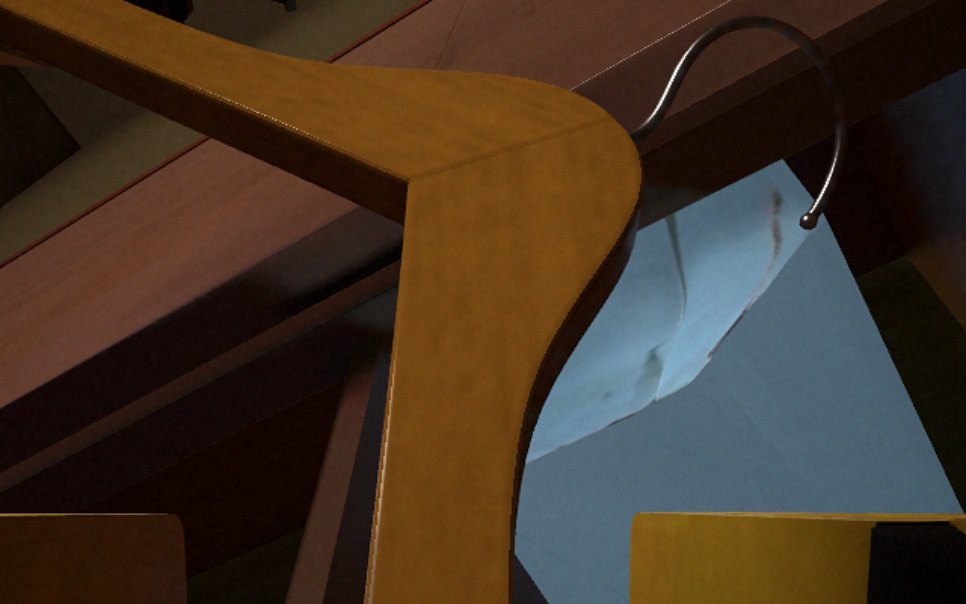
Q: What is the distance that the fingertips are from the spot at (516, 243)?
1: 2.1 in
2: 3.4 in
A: 2
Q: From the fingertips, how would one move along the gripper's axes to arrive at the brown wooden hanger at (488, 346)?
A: right: 0.4 in, up: 0.5 in and forward: 2.3 in
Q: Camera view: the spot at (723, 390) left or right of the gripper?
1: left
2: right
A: 2
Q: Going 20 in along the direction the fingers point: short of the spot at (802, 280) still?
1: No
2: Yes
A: 1
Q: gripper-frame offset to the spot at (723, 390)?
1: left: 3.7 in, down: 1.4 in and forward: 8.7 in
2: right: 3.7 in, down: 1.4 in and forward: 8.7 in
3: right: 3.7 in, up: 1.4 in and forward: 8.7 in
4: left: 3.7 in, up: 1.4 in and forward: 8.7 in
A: 2
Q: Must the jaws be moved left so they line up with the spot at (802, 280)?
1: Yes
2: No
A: 2
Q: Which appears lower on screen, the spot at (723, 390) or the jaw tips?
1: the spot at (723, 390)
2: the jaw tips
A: 2
